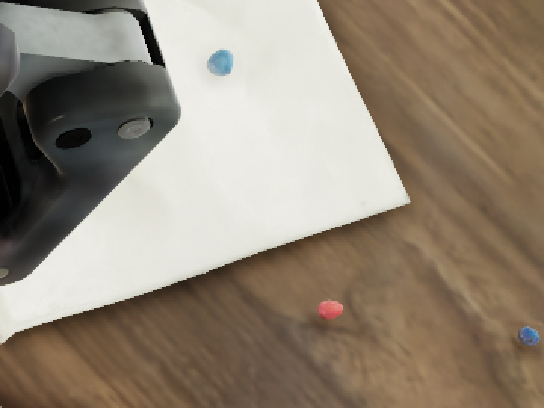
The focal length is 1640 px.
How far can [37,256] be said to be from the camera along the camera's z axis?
0.282 m

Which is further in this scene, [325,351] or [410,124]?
[410,124]

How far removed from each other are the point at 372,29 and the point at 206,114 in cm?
6.1

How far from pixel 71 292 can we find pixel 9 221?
16.8 centimetres

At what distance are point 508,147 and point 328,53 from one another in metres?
0.059

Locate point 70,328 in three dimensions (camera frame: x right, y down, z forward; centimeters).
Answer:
(-5.4, 3.4, 44.1)

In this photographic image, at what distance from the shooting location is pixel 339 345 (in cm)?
45.1

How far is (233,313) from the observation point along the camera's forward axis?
17.69 inches

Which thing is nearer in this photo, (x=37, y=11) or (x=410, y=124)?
(x=37, y=11)

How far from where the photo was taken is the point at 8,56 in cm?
23.3

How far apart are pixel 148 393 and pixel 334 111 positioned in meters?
0.100

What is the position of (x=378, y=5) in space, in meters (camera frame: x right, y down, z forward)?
(0.032, -0.060, 0.493)

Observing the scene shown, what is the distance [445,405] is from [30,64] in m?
0.234

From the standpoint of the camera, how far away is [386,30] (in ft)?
1.609

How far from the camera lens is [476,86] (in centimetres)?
48.8

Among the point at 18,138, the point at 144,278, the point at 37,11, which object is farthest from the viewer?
the point at 144,278

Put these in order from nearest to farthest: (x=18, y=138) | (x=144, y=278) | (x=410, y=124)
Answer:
(x=18, y=138) < (x=144, y=278) < (x=410, y=124)

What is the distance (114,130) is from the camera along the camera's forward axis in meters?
0.252

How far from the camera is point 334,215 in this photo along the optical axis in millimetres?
462

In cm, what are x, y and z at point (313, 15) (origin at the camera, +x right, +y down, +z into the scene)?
(1.2, -5.6, 48.4)

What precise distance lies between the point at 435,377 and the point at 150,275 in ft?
0.273

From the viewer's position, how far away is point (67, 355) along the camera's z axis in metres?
0.438

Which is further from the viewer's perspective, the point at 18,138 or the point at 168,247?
the point at 168,247
